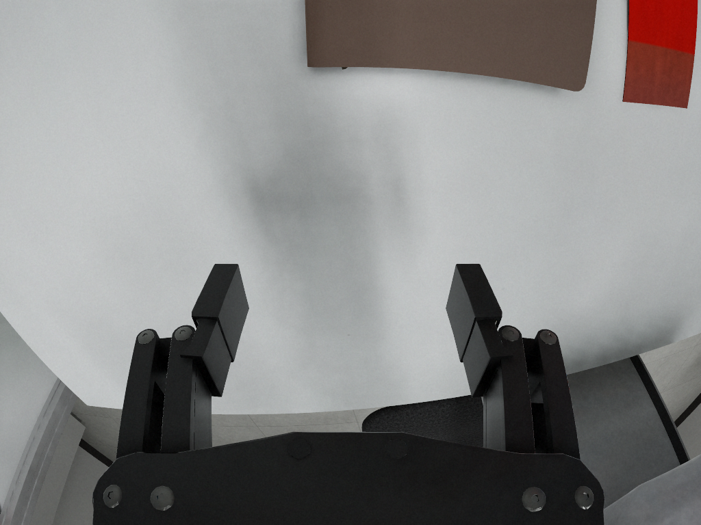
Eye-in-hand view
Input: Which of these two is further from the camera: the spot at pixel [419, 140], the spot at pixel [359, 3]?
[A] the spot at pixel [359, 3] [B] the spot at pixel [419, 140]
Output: B
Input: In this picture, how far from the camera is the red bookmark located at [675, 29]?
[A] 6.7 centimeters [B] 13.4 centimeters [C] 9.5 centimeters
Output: B
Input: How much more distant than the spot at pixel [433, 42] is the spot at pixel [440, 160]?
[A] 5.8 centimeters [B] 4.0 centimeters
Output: A
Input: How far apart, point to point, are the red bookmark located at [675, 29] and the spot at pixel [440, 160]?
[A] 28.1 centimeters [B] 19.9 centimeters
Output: B
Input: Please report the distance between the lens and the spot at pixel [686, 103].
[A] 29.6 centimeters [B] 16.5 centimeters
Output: B
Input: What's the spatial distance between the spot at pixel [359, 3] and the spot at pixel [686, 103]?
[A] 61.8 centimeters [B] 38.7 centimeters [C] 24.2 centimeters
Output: C
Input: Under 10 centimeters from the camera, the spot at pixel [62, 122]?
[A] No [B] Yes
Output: A
